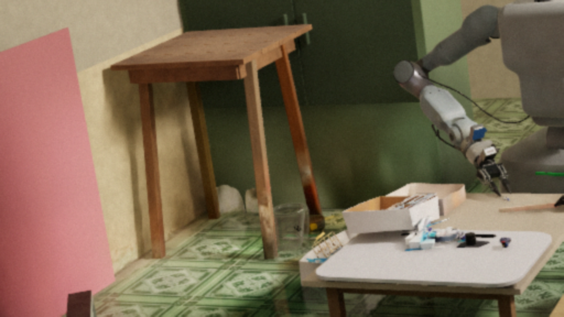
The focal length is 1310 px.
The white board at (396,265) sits 3.6 metres from the camera.
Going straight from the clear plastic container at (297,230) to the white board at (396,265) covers 1.1 metres.
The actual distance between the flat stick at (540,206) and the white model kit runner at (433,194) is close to 0.3 metres.
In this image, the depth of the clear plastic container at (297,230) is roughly 4.7 metres.
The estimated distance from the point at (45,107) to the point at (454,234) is 1.5 metres.
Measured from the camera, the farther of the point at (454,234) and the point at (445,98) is the point at (445,98).
